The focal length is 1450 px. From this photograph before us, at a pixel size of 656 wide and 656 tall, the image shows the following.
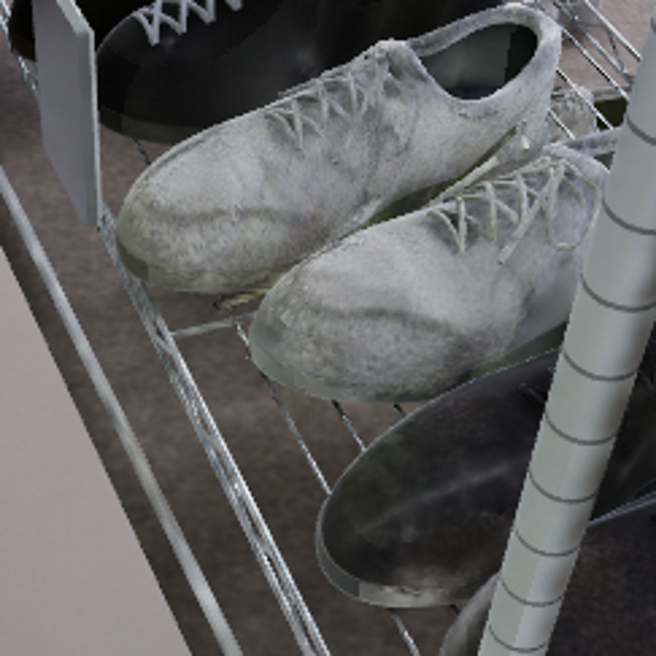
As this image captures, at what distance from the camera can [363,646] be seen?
82.5 cm

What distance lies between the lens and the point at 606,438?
0.400 metres

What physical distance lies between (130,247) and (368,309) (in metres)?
0.145

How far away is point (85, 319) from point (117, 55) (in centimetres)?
20.8

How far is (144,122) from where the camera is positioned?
0.877 m

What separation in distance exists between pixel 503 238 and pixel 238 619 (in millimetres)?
271

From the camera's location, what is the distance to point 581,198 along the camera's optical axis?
0.746 metres

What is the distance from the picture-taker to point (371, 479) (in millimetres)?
652

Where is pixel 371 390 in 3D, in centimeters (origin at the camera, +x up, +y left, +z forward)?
(-3.2, -2.2, 73.9)

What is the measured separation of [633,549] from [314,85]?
0.339 metres

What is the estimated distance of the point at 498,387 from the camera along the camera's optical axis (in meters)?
0.686

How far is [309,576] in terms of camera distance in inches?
33.75

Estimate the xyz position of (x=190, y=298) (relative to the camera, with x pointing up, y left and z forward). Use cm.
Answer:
(2.1, 9.6, 102.3)

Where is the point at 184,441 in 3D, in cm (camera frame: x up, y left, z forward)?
(-7.2, 9.1, 92.7)

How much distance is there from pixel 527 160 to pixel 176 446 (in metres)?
0.284

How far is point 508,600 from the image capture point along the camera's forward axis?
455mm

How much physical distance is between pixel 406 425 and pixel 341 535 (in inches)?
2.51

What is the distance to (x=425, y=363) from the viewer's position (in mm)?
737
